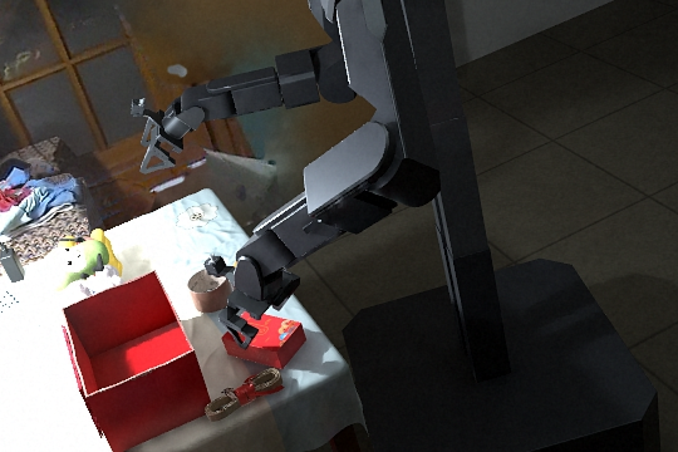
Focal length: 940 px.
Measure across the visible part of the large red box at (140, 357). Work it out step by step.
Physical span ~ 18.9 cm
Endpoints: (77, 386), (188, 337)
Span in the image = sqrt((188 - 77)**2 + (386 - 337)**2) = 121 px
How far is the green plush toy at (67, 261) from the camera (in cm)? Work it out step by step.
Physical span ~ 13.1 cm
Endpoints: (41, 275), (103, 243)
Span in the image = sqrt((103 - 41)**2 + (275 - 243)**2) = 70 px
Distance = focal length * physical span / span in the image = 940 * 13.1 / 70 = 175.9 cm
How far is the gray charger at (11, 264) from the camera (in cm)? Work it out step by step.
Physical span ~ 8.5 cm
Endpoints: (1, 244), (19, 281)
Span in the image = sqrt((19 - 1)**2 + (281 - 244)**2) = 41 px
Distance = focal length * physical span / span in the image = 940 * 8.5 / 41 = 194.9 cm
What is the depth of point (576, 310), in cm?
223.0
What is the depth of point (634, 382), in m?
2.004
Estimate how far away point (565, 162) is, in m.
3.209
